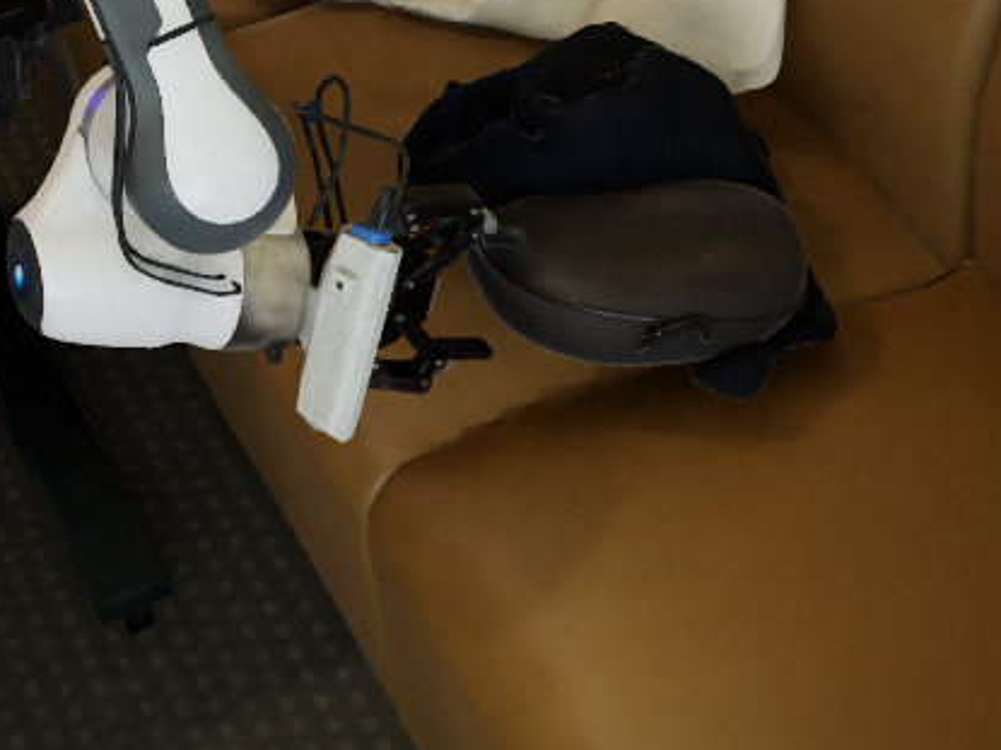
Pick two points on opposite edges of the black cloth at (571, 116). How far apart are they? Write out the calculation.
Real size ≈ 24.1 cm
Edges: (420, 117), (742, 115)
Size in the image = sqrt((742 - 420)^2 + (117 - 115)^2) = 322 px
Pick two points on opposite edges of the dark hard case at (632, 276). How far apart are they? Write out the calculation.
Real size ≈ 23.4 cm
Edges: (480, 292), (807, 259)
Size in the image = sqrt((807 - 480)^2 + (292 - 259)^2) = 329 px
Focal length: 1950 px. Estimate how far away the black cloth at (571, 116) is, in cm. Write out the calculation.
Distance = focal length * real size / size in the image = 1950 * 24.1 / 322 = 145.9 cm
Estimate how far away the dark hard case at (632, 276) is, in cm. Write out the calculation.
Distance = focal length * real size / size in the image = 1950 * 23.4 / 329 = 138.7 cm
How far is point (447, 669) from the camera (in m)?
1.33
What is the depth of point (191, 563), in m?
1.90
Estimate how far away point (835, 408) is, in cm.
139.1
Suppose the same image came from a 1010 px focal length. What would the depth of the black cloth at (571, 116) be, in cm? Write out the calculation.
Distance = focal length * real size / size in the image = 1010 * 24.1 / 322 = 75.6 cm
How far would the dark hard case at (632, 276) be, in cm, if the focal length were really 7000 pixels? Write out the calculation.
Distance = focal length * real size / size in the image = 7000 * 23.4 / 329 = 497.9 cm
